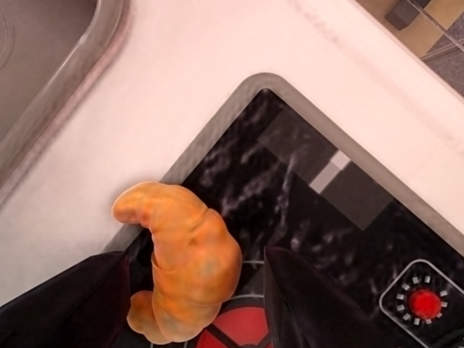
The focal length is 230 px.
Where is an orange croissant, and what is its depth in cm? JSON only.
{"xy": [179, 234], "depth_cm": 8.0}
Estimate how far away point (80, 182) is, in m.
0.10
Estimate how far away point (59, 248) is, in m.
0.11
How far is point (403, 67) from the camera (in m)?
0.10
